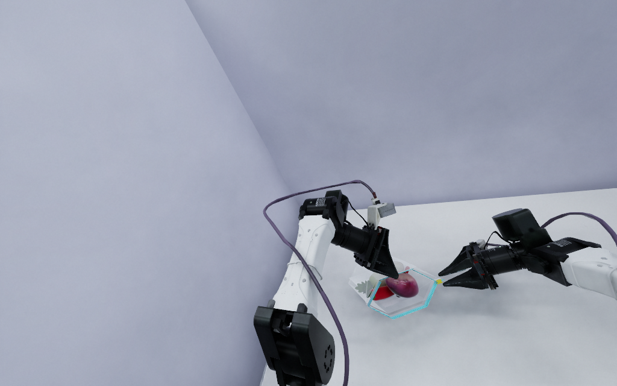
(1) Does point [112, 205] or the clear zip top bag at [360, 280] sit farther from the camera?
(A) point [112, 205] (B) the clear zip top bag at [360, 280]
Solution: B
(2) Of point [124, 295] and point [488, 0], which has the smaller depth?
(A) point [488, 0] (B) point [124, 295]
Solution: B
(3) Can you tell if point [390, 347] is more than 10 inches away from the camera?
(A) No (B) Yes
Solution: B
(4) How far do you reckon the clear zip top bag at [360, 280] is from point [488, 0]?
(A) 11.6 inches (B) 18.0 inches (C) 28.2 inches (D) 44.0 inches
Solution: C
(5) Give the range difference of point [214, 145] relative to point [112, 64].
(A) 5.6 inches (B) 8.3 inches
Solution: B
